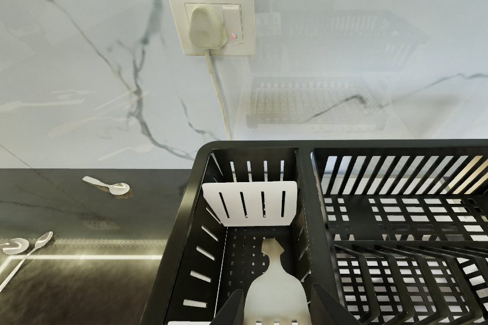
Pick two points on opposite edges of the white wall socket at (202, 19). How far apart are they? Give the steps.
True size ≈ 11.9 cm
Endpoints: (173, 19), (254, 19)
Size in pixels = 254 - 173 = 81 px
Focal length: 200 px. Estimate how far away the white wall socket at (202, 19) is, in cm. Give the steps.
Depth = focal length * true size / size in pixels = 200 * 11.9 / 81 = 29.4 cm
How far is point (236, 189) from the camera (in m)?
0.189
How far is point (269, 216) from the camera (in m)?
0.226
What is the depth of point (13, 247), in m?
0.416
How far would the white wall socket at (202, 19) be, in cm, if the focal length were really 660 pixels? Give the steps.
Depth = focal length * true size / size in pixels = 660 * 11.9 / 81 = 97.0 cm
